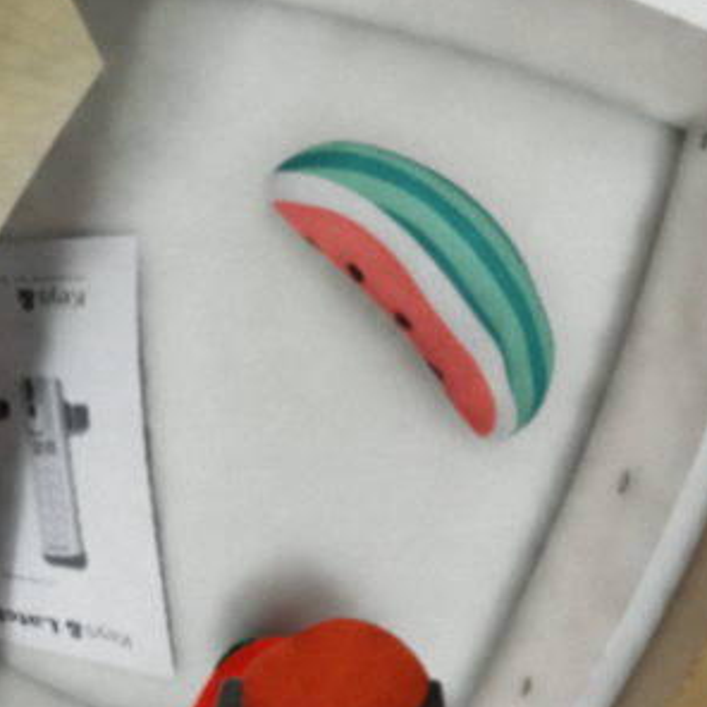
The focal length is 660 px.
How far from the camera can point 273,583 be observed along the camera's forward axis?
28.7 cm

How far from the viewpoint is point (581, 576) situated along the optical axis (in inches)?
8.70

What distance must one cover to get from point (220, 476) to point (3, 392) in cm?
11.3

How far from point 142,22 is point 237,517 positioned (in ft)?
0.732

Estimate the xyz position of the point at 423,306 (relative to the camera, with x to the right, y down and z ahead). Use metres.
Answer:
(0.022, -0.015, 0.208)

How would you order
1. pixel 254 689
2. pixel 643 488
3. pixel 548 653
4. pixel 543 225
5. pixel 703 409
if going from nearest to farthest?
1. pixel 254 689
2. pixel 703 409
3. pixel 643 488
4. pixel 548 653
5. pixel 543 225

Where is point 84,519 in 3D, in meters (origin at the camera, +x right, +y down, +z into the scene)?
(-0.126, 0.078, 0.287)

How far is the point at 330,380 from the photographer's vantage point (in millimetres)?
271

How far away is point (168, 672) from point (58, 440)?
0.408 feet

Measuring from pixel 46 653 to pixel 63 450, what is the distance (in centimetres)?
12.5

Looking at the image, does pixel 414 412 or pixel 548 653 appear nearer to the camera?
pixel 548 653

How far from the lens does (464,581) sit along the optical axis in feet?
0.913

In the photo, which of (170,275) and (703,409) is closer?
(703,409)

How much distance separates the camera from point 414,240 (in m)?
0.201

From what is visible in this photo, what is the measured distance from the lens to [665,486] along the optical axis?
0.182 metres

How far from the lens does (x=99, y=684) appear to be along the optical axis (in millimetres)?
307

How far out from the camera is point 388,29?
0.248 metres
